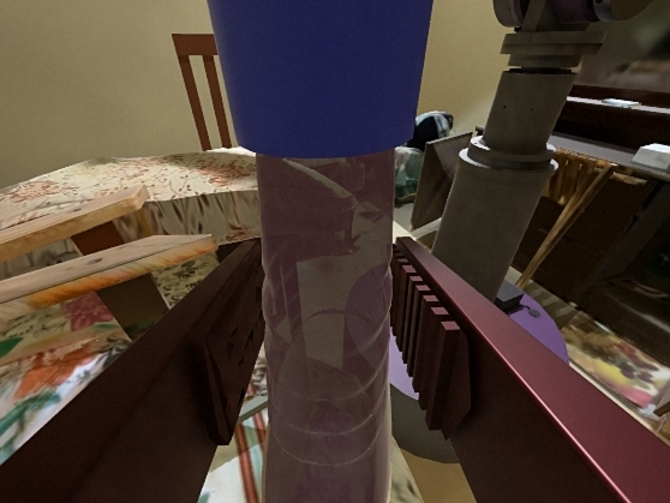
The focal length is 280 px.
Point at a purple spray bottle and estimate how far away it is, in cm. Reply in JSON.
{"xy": [310, 426], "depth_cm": 6.3}
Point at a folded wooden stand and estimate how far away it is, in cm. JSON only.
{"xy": [586, 183], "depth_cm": 90.4}
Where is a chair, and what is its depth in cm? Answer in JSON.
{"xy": [196, 46], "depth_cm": 134.1}
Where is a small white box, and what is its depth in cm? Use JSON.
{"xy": [646, 159], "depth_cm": 91.9}
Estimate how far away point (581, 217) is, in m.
1.122
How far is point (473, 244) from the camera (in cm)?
55.0
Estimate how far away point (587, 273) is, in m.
1.150
